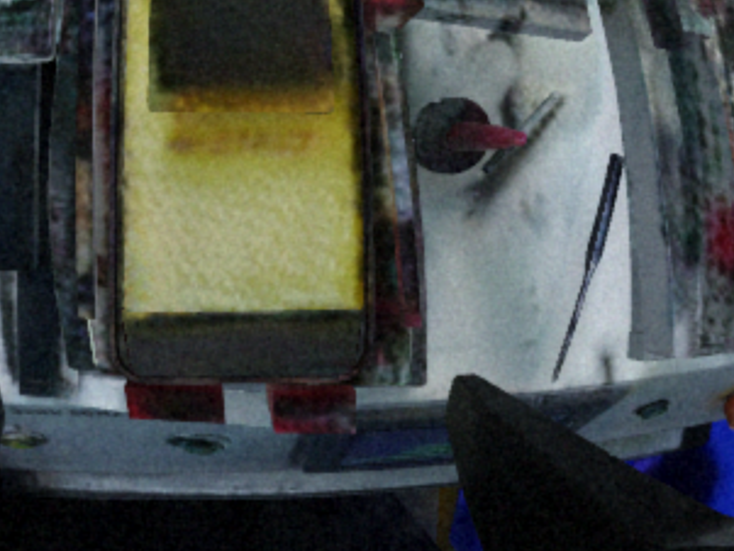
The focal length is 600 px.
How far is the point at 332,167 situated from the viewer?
0.510ft

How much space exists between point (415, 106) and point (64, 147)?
147 mm

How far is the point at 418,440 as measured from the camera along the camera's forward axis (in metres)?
0.292

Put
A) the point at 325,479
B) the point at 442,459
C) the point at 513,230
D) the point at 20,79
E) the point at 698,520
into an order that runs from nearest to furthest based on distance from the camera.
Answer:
the point at 698,520
the point at 20,79
the point at 513,230
the point at 442,459
the point at 325,479

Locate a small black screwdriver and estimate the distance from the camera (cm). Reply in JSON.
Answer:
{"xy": [603, 227], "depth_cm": 27.1}

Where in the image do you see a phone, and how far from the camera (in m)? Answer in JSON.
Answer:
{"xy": [230, 74], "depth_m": 0.148}

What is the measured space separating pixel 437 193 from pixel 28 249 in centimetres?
16.6

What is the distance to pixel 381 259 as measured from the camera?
17.0 cm

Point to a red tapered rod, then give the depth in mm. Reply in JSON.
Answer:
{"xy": [462, 135], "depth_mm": 228}

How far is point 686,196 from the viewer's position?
0.770ft

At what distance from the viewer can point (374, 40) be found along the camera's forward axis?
166 millimetres

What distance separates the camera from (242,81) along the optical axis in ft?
0.487

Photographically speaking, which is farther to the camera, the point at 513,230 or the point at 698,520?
the point at 513,230

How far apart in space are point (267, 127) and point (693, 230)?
18.8 centimetres

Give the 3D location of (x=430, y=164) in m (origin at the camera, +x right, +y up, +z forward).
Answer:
(0.027, 0.045, 0.245)

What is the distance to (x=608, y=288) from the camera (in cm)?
27.9

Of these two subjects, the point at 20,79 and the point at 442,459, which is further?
the point at 442,459

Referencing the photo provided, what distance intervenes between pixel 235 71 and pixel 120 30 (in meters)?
0.035

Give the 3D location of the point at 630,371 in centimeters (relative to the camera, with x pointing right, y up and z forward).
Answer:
(13.5, -4.7, 28.4)

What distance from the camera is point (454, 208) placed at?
258 mm
